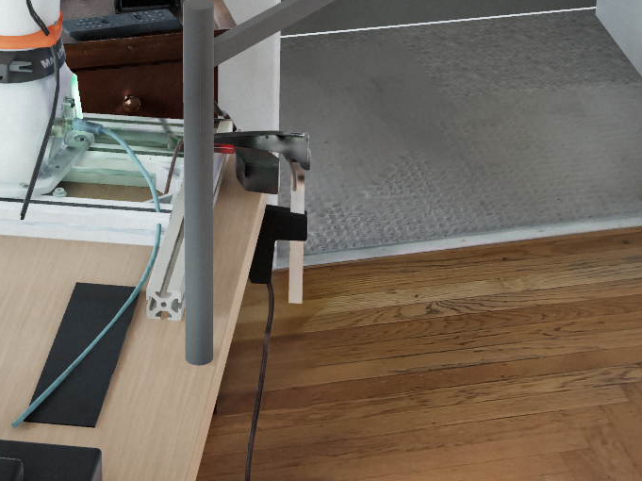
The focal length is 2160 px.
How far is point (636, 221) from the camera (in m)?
3.990
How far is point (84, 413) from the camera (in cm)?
219.9
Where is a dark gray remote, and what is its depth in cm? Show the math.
Location: (162, 21)
Edge pixels: (65, 32), (178, 19)
Size in the image = √((178 − 65)² + (32 − 19)²) = 114 px
True size ≈ 17.3 cm
Distance = focal length × true size ÷ size in the image = 2160 × 17.3 ÷ 114 = 327.8 cm
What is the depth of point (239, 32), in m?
2.157
